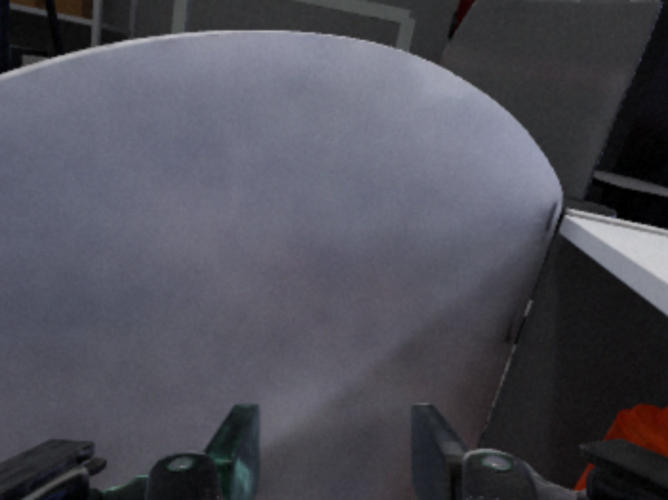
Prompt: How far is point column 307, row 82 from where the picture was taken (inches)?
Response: 5.7 inches

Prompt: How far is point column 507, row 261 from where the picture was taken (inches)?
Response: 9.1 inches

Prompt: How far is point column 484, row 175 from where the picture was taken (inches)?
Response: 7.9 inches

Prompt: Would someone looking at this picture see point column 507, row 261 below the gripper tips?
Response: no

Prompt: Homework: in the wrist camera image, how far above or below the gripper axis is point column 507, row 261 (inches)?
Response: 1.8 inches up

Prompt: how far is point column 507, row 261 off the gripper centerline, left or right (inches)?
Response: 3.3 inches to the right

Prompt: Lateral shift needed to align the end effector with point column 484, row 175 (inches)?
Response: 2.5 inches to the right

